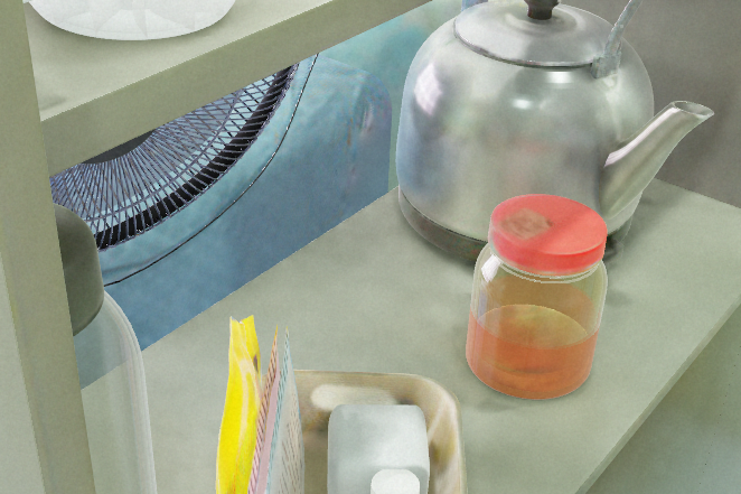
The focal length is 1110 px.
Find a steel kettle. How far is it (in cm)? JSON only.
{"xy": [489, 143], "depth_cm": 91.3}
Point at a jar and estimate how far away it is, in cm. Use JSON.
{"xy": [515, 351], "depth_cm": 81.2}
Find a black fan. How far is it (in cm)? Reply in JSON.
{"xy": [104, 196], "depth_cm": 110.1}
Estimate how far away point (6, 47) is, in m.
0.232
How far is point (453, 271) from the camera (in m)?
0.973
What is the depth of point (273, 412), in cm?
67.4
